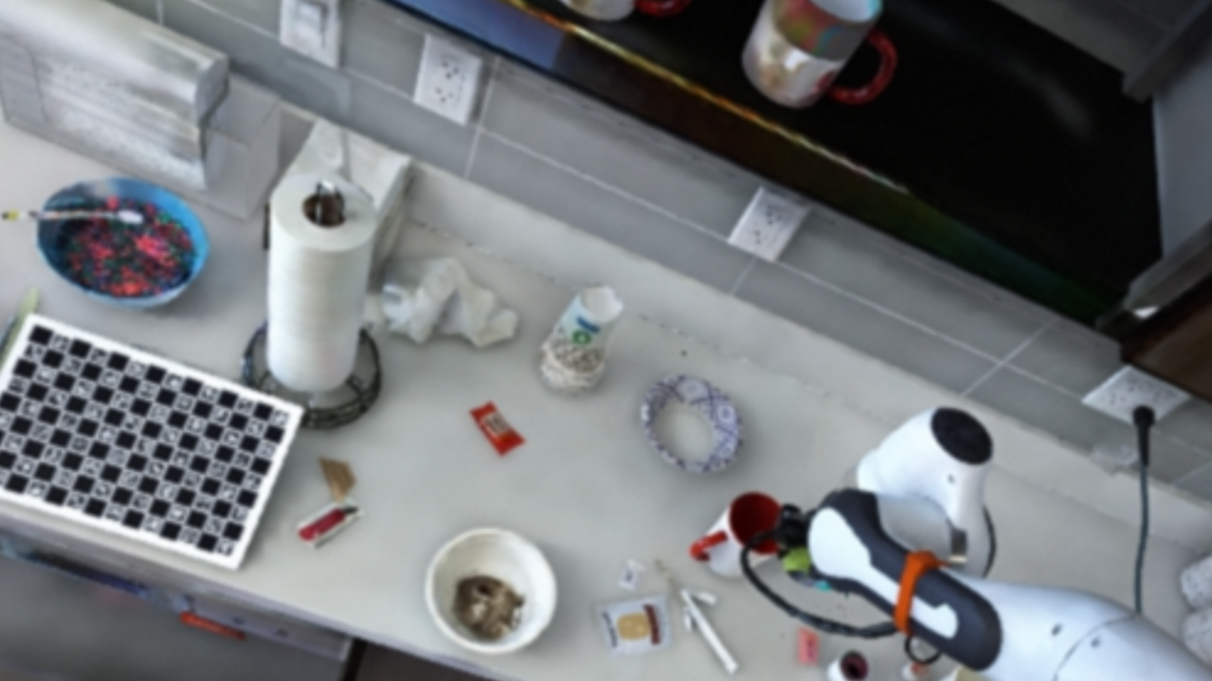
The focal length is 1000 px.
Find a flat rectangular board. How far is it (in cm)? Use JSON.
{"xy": [82, 424], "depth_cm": 110.5}
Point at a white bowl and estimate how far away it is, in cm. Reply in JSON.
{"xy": [480, 593], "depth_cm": 123.3}
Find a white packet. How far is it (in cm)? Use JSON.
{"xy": [645, 623], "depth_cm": 129.3}
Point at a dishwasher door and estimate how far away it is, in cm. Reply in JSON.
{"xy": [242, 667], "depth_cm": 140.7}
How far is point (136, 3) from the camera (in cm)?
121.9
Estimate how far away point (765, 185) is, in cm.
127.1
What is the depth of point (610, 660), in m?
1.264
